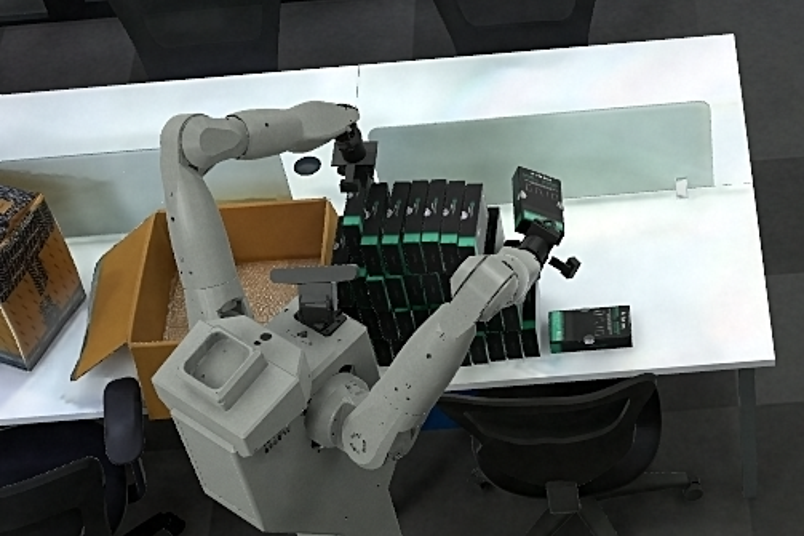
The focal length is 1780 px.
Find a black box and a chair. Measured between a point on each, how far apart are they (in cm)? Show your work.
Black box: at (526, 183), depth ~ 401.6 cm
Chair: at (585, 455), depth ~ 428.1 cm
Difference across the image ~ 64.0 cm
Depth difference = 428.1 - 401.6 = 26.5 cm
Straight-line distance = sqrt(difference across the image**2 + depth difference**2) = sqrt(64.0**2 + 26.5**2) = 69.3 cm
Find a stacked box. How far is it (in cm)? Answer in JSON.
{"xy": [469, 247], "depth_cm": 401.2}
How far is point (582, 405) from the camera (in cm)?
397.0
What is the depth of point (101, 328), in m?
4.344
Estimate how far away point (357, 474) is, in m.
3.814
